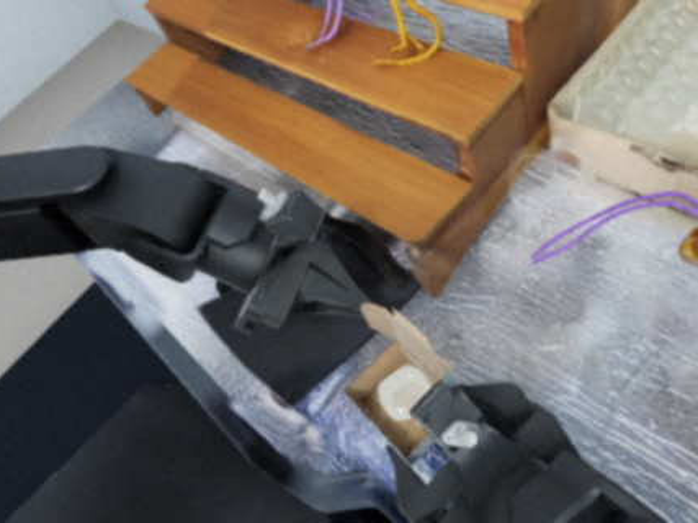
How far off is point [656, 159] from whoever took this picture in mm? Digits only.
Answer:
427
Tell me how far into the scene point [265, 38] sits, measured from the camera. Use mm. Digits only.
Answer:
555
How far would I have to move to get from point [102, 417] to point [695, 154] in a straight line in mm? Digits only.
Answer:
942
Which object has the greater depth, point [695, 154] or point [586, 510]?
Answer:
point [695, 154]
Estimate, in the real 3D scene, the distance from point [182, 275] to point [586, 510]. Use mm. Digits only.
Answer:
303
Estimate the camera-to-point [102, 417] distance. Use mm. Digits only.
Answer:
960
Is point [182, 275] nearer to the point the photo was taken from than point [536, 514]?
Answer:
No
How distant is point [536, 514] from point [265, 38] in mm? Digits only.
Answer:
479
